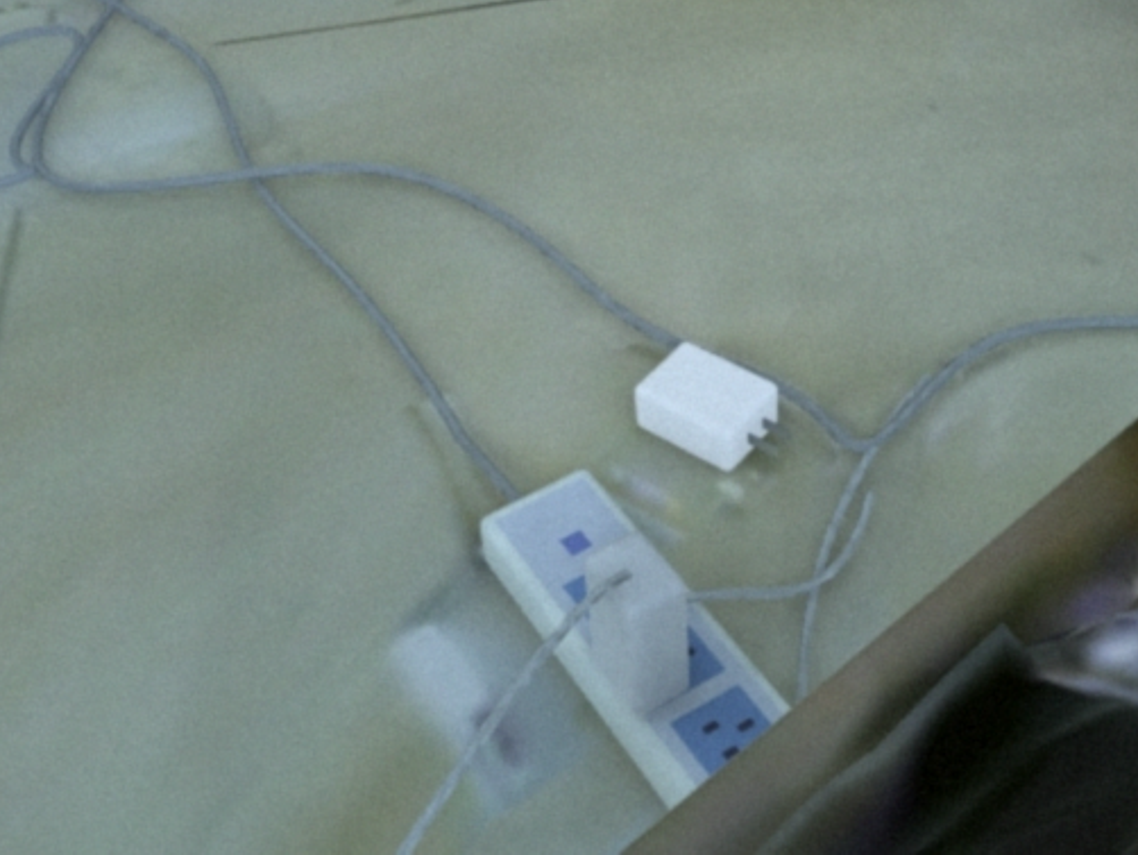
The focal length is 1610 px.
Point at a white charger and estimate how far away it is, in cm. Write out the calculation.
Location: (719, 402)
Endpoints: (648, 376), (766, 435)
Size in the image = √((766 - 648)² + (435 - 376)²) = 132 px
Real size ≈ 6.1 cm
Distance = focal length · real size / size in the image = 1610 · 6.1 / 132 = 74.4 cm
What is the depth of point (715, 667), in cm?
62.9
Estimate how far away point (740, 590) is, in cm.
66.2
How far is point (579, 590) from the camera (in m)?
0.662
